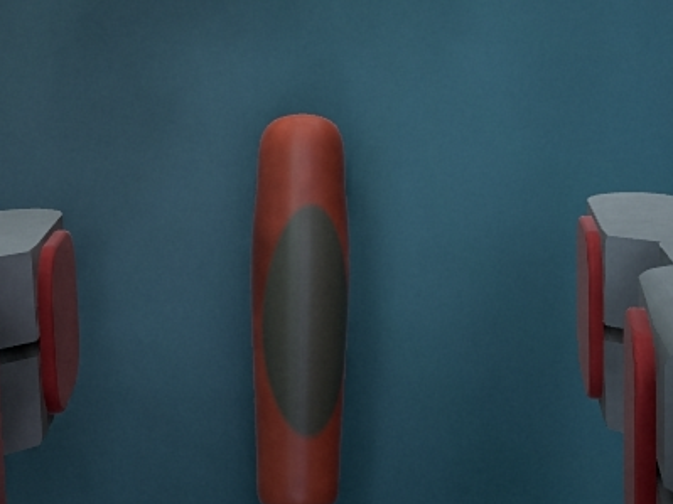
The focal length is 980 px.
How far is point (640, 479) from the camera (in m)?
0.12
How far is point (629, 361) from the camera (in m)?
0.12
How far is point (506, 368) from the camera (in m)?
0.27
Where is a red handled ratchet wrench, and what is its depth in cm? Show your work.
Position in the image: (302, 174)
Opposite edges: (251, 321), (347, 321)
Size in the image = 347 - 251 = 96 px
Physical size ≈ 2.3 cm
Depth = focal length * physical size / size in the image = 980 * 2.3 / 96 = 23.5 cm
